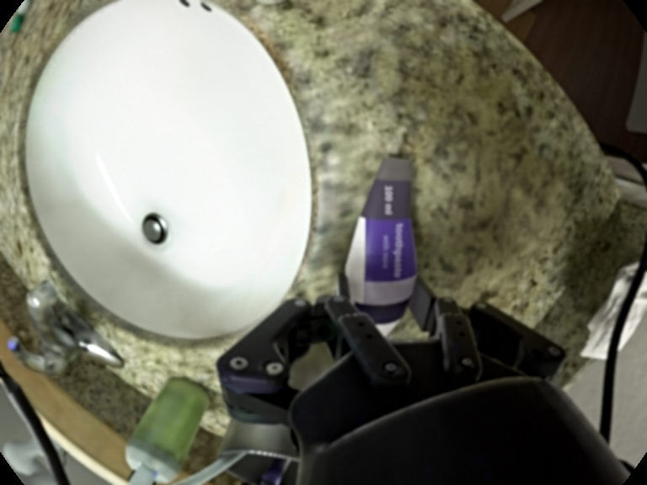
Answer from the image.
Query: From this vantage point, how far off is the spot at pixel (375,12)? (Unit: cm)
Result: 12.4 cm, roughly.
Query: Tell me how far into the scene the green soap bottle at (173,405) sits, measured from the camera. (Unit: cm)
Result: Depth: 20.9 cm.
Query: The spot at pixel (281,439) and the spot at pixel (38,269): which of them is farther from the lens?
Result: The spot at pixel (38,269) lies farther out.
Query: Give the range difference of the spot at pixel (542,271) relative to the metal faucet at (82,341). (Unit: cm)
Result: Estimated -4.2 cm.
